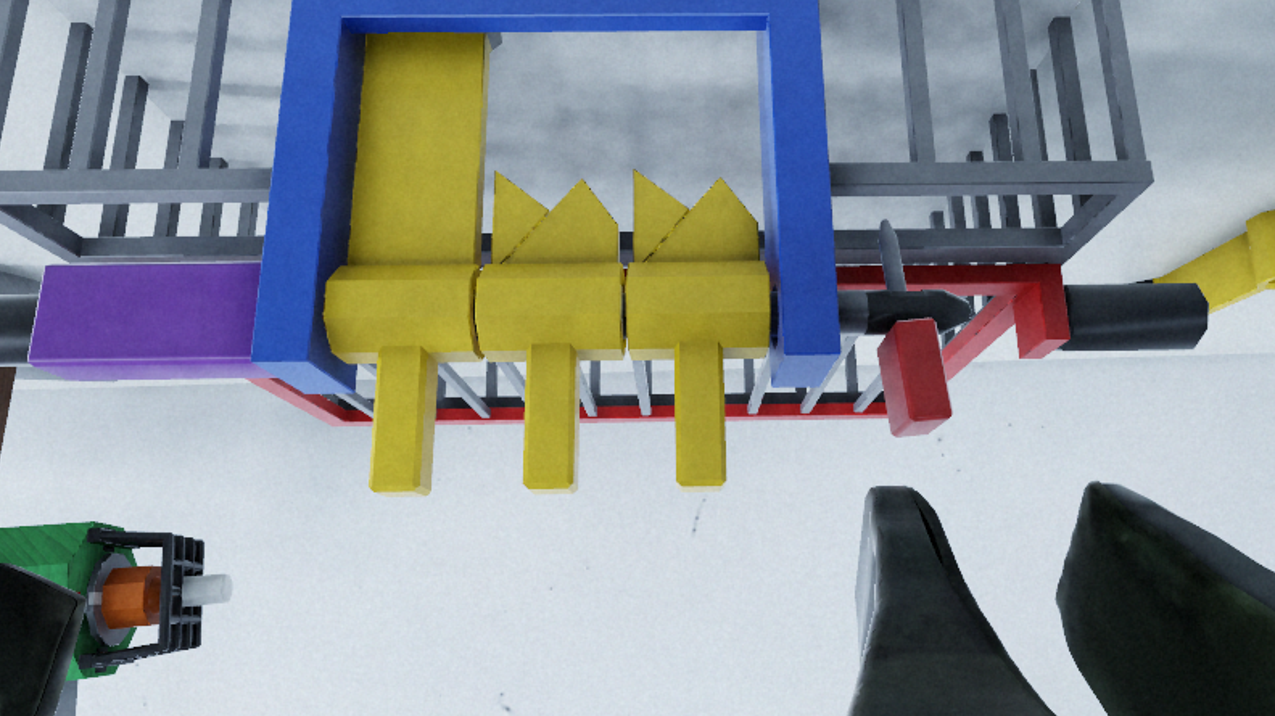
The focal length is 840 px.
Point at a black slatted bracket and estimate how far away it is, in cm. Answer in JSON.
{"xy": [176, 580], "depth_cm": 37.1}
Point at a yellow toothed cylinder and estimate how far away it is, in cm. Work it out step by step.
Position in the image: (720, 282)
Edge pixels: (698, 201), (698, 492)
Size in the image = 492 - 201 = 291 px
Real size ~ 5.6 cm
Depth = focal length * real size / size in the image = 840 * 5.6 / 291 = 16.2 cm
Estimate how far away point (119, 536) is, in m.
0.360
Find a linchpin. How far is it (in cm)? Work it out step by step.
Position in the image: (903, 366)
Edge pixels: (904, 320), (923, 434)
Size in the image = sqrt((923 - 904)**2 + (434 - 320)**2) = 116 px
Real size ~ 2.2 cm
Depth = focal length * real size / size in the image = 840 * 2.2 / 116 = 15.9 cm
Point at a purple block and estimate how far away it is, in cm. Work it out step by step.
Position in the image: (200, 314)
Edge pixels: (150, 262), (152, 379)
Size in the image = sqrt((152 - 150)**2 + (379 - 262)**2) = 117 px
Real size ~ 2.2 cm
Depth = focal length * real size / size in the image = 840 * 2.2 / 117 = 15.8 cm
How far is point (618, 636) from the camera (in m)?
0.473
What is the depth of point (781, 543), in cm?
48.1
